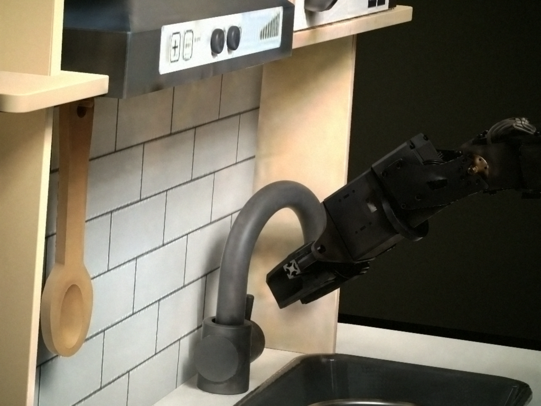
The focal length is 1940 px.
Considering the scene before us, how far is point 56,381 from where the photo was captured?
1.134m

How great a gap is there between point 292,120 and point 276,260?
0.107m

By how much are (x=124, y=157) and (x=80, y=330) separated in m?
0.148

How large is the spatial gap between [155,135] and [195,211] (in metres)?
0.112

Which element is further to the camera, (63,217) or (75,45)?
(63,217)

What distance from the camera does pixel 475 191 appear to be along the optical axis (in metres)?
1.193

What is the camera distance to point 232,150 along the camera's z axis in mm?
1408

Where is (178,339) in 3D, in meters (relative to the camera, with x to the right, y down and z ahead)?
(-0.064, 0.094, 1.344)

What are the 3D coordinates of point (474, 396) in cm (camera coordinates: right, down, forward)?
(15.0, 14.1, 141.9)

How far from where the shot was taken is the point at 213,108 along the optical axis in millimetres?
1353

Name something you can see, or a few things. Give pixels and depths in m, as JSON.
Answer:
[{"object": "wooden spoon", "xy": [62, 294], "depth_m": 1.072}, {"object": "tap spout", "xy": [268, 200], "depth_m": 1.355}]

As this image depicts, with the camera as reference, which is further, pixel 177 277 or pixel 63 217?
pixel 177 277

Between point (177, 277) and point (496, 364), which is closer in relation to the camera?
point (177, 277)

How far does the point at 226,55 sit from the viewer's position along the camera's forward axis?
3.328ft

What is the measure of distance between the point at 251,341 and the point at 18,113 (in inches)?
20.64

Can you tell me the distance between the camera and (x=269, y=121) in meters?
1.457

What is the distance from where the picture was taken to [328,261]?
124.7 centimetres

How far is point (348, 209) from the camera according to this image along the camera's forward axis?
4.100 feet
